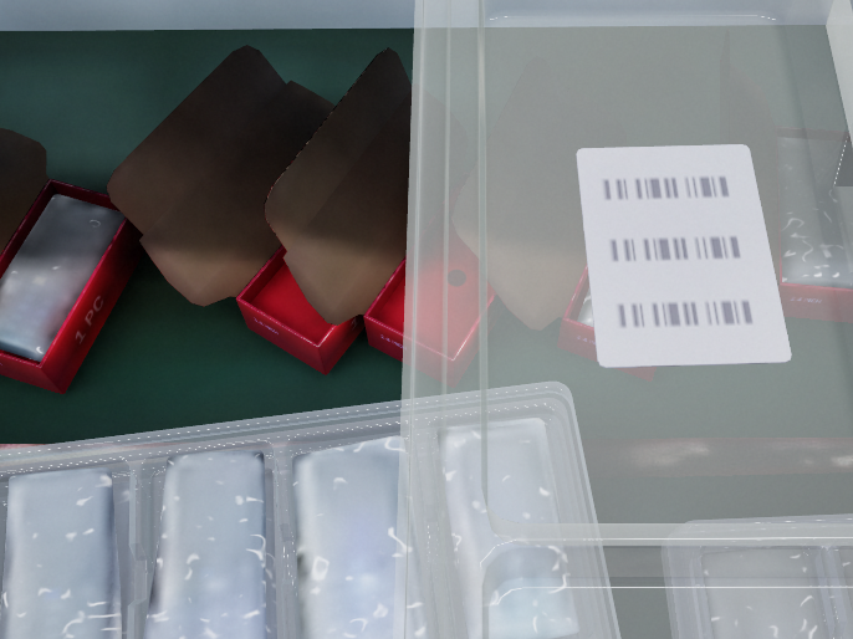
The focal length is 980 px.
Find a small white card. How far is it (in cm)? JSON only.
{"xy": [667, 226], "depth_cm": 19.9}
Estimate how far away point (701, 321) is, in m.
0.189
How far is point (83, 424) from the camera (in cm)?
66.5
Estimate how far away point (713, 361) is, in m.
0.185
